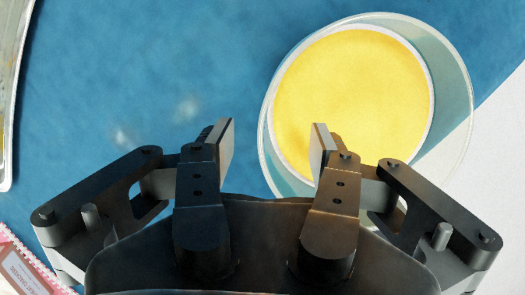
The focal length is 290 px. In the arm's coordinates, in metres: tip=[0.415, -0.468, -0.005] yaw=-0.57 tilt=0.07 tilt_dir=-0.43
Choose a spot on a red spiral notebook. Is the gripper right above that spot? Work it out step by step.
Red spiral notebook: at (3, 233)
Where the gripper would land: (269, 119)
Offset right in the image ~ -0.342 m
Offset up in the image ~ -0.174 m
Image right, in the arm's axes = (cos(yaw), sin(yaw)) = (cos(-0.57), sin(-0.57)) = (0.842, -0.540)
Image up, in the arm's axes = (-sin(yaw), cos(yaw)) = (0.540, 0.842)
Move = offset right * image right + offset up * image up = -0.342 * (0.842, -0.540) + (-0.174) * (0.540, 0.842) = (-0.382, 0.038) m
Goal = tip + move = (0.415, -0.468) + (-0.382, 0.038) = (0.033, -0.430) m
Length of the move = sqrt((-0.382)**2 + 0.038**2) = 0.384 m
Lined up (within 0.02 m)? 0.384 >= 0.02, so no
